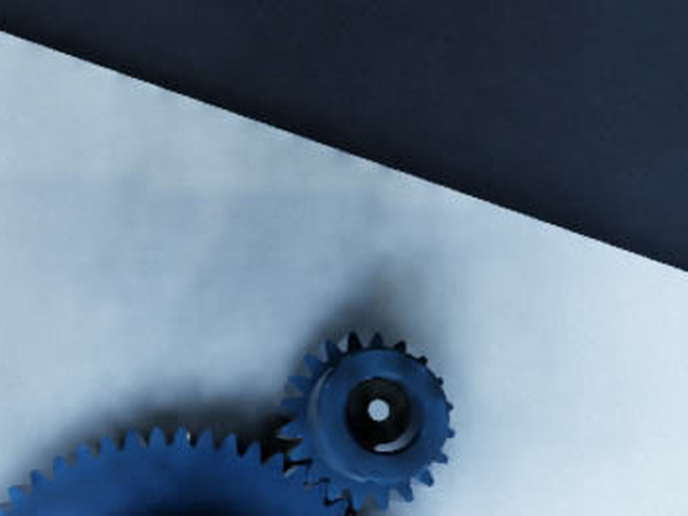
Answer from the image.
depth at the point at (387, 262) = 12.1 cm
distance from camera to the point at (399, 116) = 13.4 cm
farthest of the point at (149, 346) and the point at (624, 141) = The point at (624, 141)
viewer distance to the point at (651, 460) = 11.9 cm
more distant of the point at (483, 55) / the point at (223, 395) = The point at (483, 55)
